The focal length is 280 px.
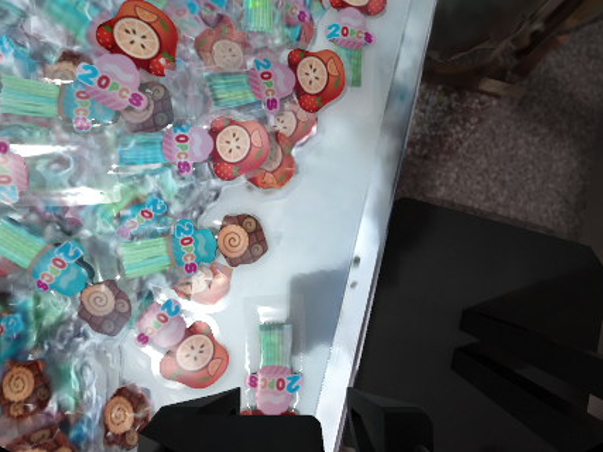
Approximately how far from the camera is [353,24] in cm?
28.2

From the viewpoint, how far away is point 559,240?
0.695 meters

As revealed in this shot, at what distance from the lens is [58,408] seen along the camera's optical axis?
9.06 inches

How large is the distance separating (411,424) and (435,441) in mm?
725

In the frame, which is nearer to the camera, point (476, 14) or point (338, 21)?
point (338, 21)

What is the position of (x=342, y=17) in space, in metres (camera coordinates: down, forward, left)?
(-0.213, 0.281, -0.041)

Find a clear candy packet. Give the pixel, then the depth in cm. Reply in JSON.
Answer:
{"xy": [277, 386], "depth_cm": 25.3}

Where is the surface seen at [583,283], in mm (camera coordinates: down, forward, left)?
(140, 689, -692)

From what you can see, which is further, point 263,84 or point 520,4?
point 520,4

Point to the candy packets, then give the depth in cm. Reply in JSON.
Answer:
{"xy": [95, 125], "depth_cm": 22.3}

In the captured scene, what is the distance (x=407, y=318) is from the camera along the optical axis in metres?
0.665

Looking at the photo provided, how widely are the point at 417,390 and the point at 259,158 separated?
678 millimetres

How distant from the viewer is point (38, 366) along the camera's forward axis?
222 millimetres

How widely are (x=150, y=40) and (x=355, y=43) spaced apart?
0.191 metres

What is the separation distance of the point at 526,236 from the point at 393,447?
77.7 cm

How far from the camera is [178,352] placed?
0.254 meters

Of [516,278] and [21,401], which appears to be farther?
[516,278]

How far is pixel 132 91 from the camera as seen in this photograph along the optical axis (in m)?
0.228

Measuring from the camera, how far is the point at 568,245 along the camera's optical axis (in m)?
0.695
